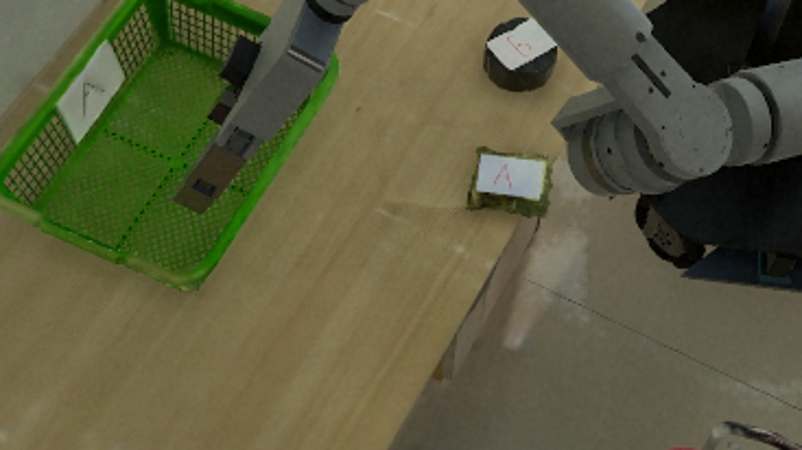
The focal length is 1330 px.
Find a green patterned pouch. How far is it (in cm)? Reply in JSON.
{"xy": [525, 197], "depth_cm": 153.2}
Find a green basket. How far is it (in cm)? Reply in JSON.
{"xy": [95, 95], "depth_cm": 152.7}
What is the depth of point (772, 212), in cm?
210.8
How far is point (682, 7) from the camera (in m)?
2.30
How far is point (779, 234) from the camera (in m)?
2.09
